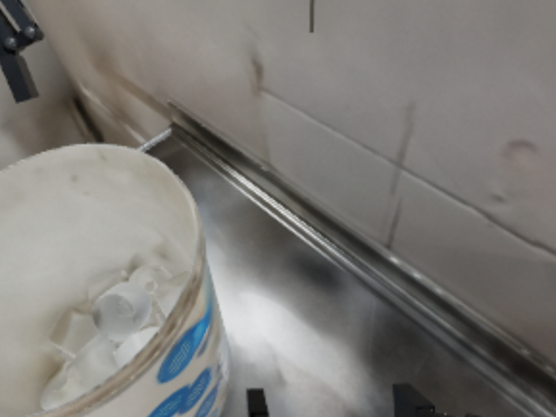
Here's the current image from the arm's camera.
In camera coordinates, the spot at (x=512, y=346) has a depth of 45.5 cm.
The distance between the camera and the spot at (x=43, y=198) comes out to 36.1 cm.
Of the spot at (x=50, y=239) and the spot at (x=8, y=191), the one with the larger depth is the spot at (x=50, y=239).
